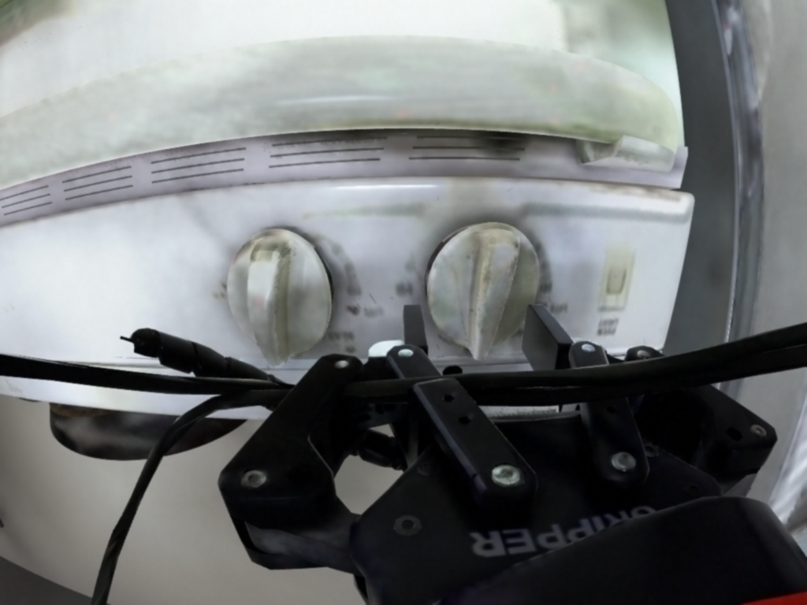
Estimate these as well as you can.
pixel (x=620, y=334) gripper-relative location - 88 millimeters to the right, 19 millimeters down, 22 millimeters forward.
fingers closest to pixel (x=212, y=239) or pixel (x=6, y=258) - Pixel (x=212, y=239).
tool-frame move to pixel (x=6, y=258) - 267 millimeters to the left, 34 millimeters up, 21 millimeters forward.
